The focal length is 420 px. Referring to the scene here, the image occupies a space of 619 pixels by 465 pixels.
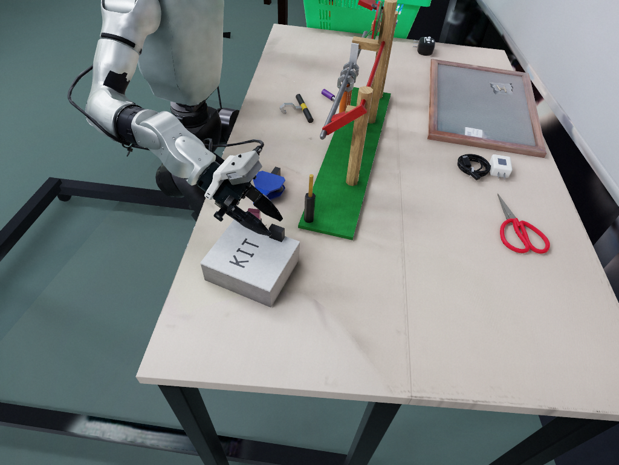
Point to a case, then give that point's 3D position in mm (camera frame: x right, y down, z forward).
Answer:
(252, 277), at (-90, 70, 664)

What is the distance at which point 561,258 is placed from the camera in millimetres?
780

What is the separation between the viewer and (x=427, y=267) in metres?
0.75

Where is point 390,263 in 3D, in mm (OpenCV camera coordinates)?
(145, 55, 758)

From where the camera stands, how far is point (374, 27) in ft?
2.76

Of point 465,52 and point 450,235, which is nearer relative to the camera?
point 450,235

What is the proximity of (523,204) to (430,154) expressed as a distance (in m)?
0.23

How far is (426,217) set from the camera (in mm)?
836

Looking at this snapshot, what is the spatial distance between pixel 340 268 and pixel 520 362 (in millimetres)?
316

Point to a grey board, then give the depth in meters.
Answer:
(459, 113), 1.067 meters

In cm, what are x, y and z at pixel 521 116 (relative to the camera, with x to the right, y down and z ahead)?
(53.8, -29.3, 107.0)

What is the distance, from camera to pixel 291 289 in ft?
2.33

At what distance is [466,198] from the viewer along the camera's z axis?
878mm

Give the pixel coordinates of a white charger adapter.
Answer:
(501,163)

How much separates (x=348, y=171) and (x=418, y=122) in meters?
0.32

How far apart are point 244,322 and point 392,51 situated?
3.313 feet

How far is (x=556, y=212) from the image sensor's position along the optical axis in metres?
0.86

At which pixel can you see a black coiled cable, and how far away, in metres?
(468, 158), 0.937 metres

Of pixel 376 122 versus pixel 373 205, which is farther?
pixel 376 122

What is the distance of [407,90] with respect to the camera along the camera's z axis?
45.43 inches

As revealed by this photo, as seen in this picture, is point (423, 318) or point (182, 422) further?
point (182, 422)

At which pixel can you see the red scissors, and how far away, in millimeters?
(515,221), 827 millimeters
